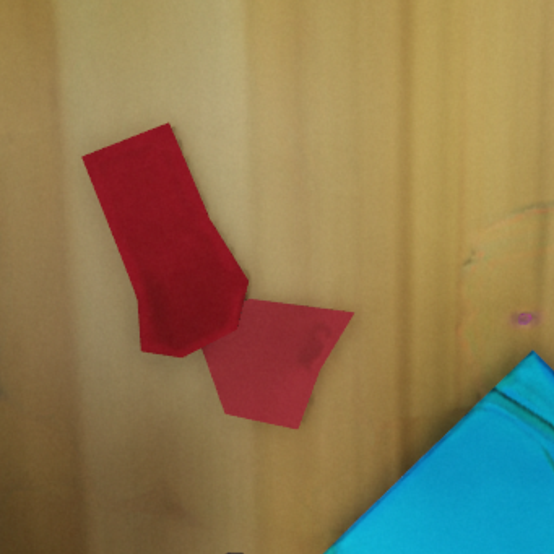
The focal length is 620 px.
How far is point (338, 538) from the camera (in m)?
0.19
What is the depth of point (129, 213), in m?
0.18
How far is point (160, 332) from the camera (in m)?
0.18
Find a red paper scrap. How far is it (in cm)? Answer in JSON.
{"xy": [267, 345], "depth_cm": 18.7}
